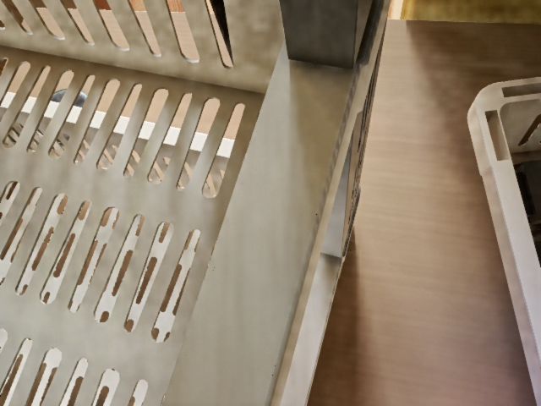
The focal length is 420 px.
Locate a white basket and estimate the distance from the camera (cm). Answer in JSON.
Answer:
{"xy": [274, 158], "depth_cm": 8.2}

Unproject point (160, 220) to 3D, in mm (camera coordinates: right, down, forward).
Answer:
(-44, 7, 167)

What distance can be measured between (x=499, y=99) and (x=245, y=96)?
23.2 centimetres

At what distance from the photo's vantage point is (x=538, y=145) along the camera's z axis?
14.63 inches

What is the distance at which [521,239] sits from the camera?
0.930 ft

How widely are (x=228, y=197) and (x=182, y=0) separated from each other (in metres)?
0.073

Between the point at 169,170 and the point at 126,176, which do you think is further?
the point at 126,176

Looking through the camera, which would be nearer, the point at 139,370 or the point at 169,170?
the point at 139,370

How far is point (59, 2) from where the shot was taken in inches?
6.67

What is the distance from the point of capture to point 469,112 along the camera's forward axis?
1.089 feet

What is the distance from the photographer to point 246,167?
0.270ft

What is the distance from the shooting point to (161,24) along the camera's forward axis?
0.162 meters

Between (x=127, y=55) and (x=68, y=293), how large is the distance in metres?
0.103

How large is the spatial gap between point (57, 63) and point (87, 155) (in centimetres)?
5.3

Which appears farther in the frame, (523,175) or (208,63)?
(523,175)

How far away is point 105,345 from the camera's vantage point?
6.07 inches

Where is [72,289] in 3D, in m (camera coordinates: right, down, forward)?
(-0.077, 0.033, 0.163)

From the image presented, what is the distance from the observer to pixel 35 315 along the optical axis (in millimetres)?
161
